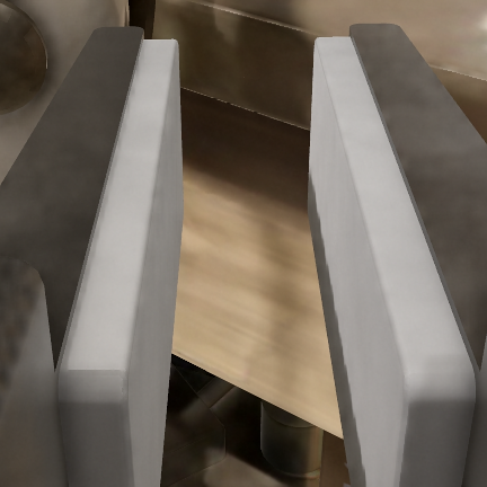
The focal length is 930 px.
Prompt: Can you tell me how I should move the hand, sideways, vertically and forward or back, to get to the spot at 255,313? Give it in inches.
Response: right 0.3 / down 4.1 / forward 4.7

Prompt: what move, relative to the hand itself, reaches the spot at 201,209
Give it in inches.
Response: left 0.3 / down 3.0 / forward 5.0

Prompt: is the gripper right of the spot at 21,105
Response: yep

